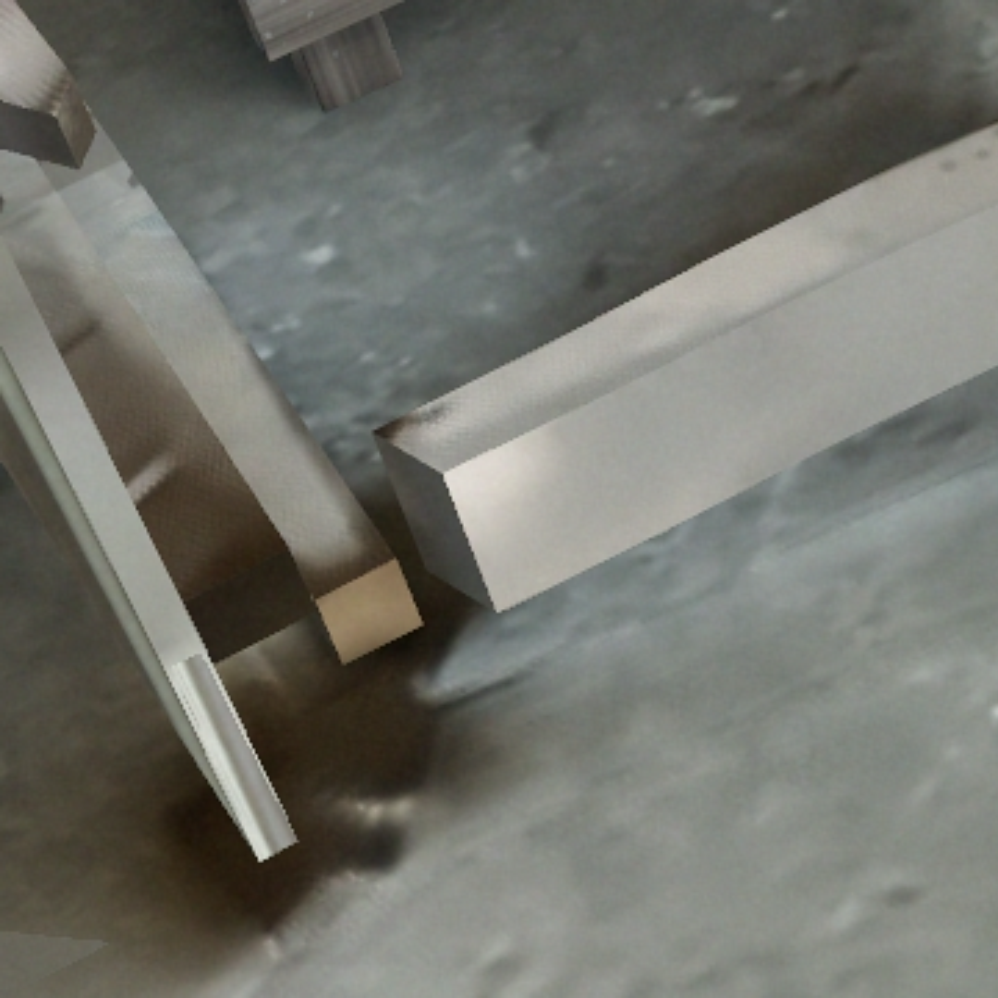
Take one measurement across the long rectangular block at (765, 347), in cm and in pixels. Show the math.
True size ~ 9.7 cm
Edge pixels: (720, 253), (816, 451)
Size in pixels = sqrt((816 - 720)**2 + (451 - 253)**2) = 220 px
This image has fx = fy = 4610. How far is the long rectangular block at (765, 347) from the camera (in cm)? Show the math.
Distance = focal length * true size / size in pixels = 4610 * 9.7 / 220 = 203.3 cm
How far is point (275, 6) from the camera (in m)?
2.279
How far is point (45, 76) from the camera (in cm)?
179.4
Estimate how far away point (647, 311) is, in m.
1.977
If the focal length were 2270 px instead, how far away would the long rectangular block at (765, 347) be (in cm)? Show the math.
Distance = focal length * true size / size in pixels = 2270 * 9.7 / 220 = 100.1 cm
